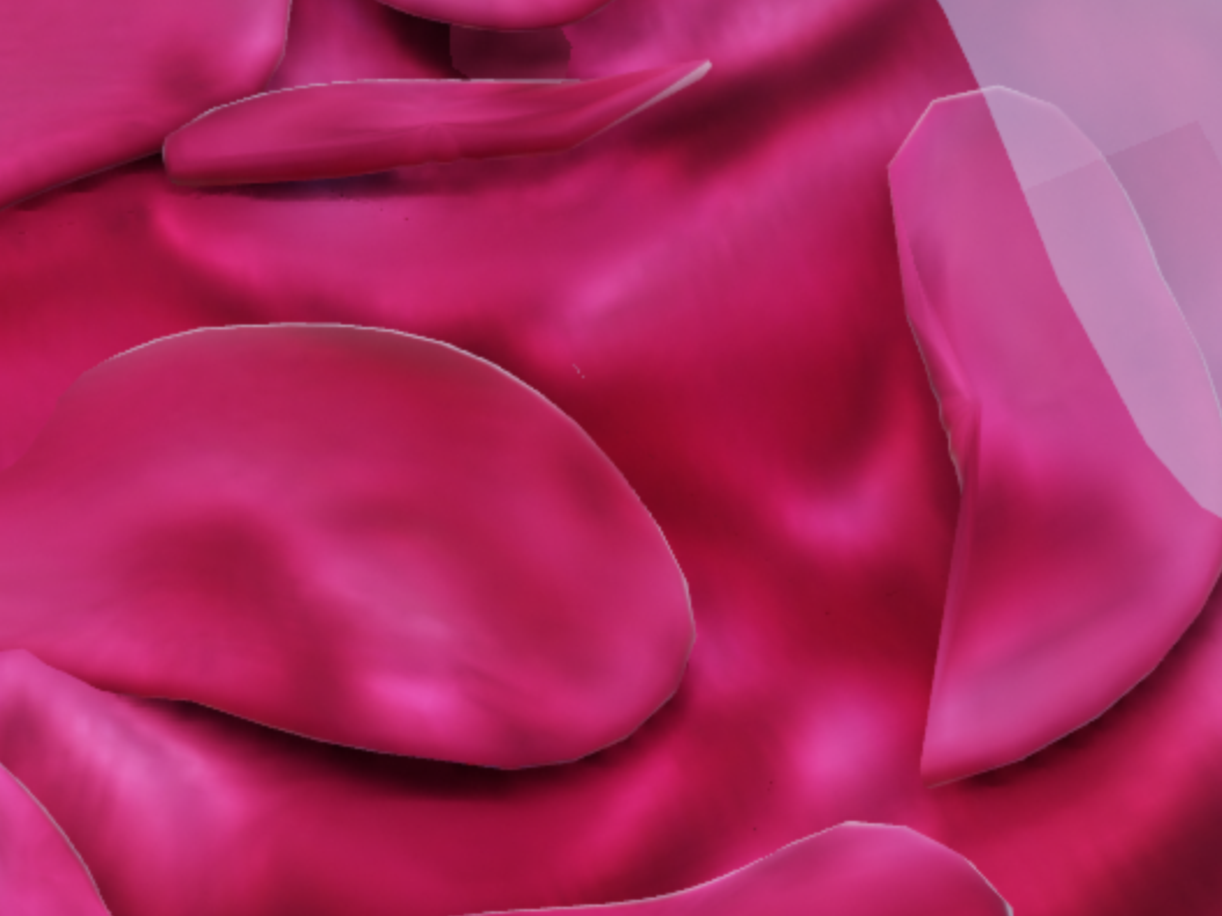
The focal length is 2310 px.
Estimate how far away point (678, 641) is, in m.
0.173
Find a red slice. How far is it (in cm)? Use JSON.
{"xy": [462, 608], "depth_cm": 16.5}
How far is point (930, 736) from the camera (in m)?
0.156
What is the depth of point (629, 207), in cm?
21.2
